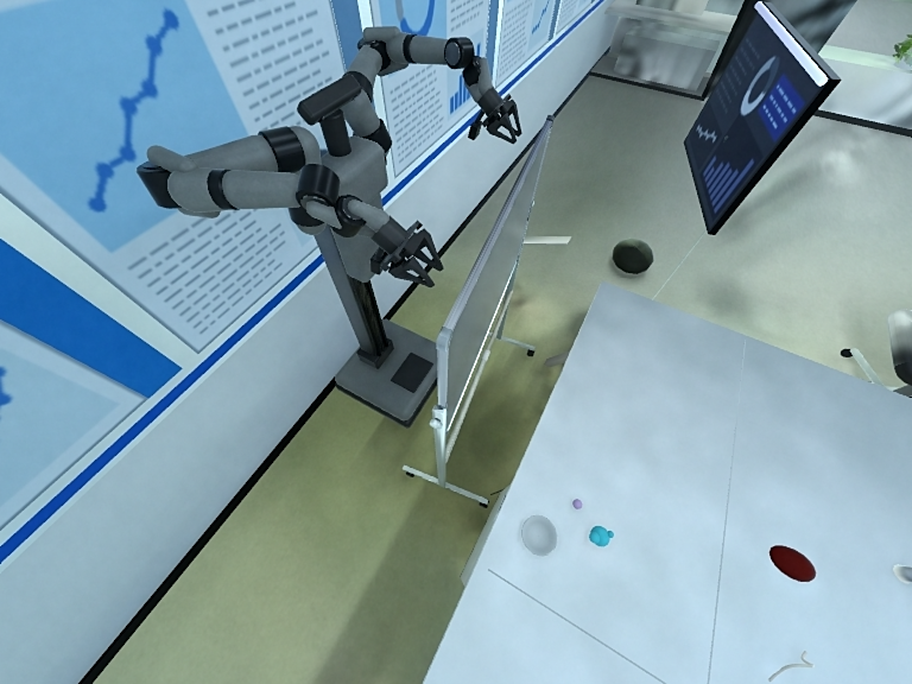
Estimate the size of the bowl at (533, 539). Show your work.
True size ~ 9.6 cm
Edges: (527, 547), (552, 523)
Size in the image = sqrt((552 - 527)**2 + (547 - 523)**2) = 35 px
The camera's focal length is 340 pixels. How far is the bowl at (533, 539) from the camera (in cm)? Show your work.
Depth = focal length * true size / size in the image = 340 * 9.6 / 35 = 93.3 cm
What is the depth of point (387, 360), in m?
1.864
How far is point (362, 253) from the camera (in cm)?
107.6
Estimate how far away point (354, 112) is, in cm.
87.1
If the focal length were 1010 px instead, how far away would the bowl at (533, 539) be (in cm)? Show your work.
Depth = focal length * true size / size in the image = 1010 * 9.6 / 35 = 277.0 cm
